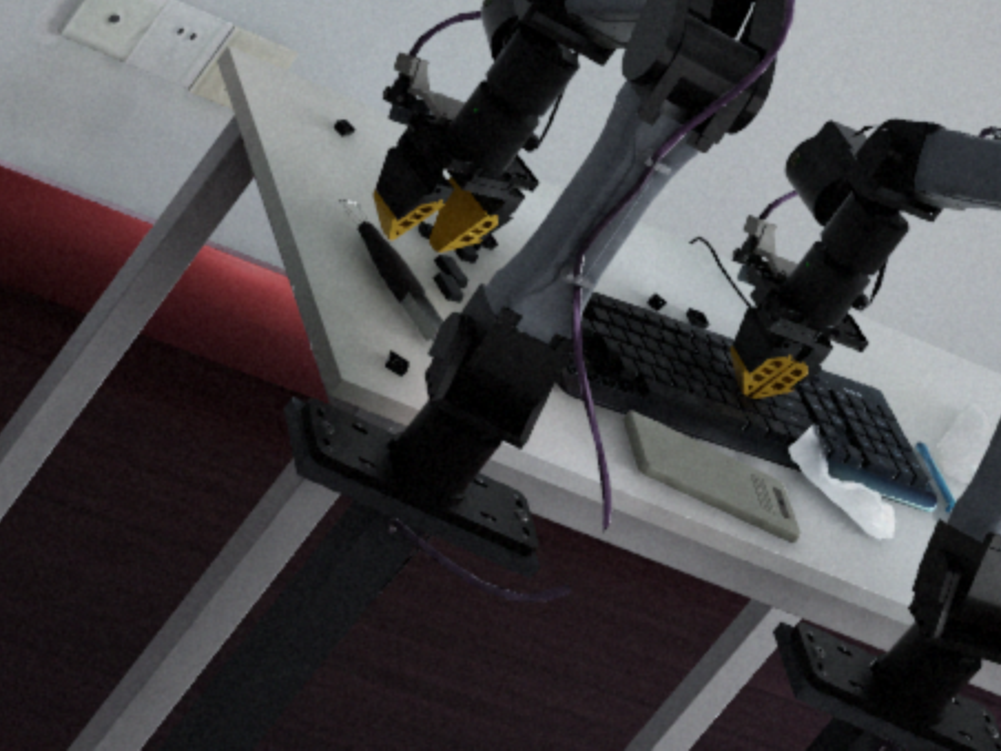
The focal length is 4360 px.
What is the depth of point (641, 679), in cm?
484.8
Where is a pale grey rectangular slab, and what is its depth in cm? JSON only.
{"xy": [680, 461], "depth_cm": 350.6}
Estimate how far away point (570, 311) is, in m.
3.168
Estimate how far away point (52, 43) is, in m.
4.535
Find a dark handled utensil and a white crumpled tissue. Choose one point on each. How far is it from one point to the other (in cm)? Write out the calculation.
Dark handled utensil: pixel (399, 275), depth ≈ 345.5 cm
White crumpled tissue: pixel (875, 515), depth ≈ 362.3 cm
Gap in the image plane ≈ 44.8 cm
Depth gap = 362.3 - 345.5 = 16.8 cm
Distance = √(gap in the image plane² + depth gap²) = √(44.8² + 16.8²) = 47.8 cm
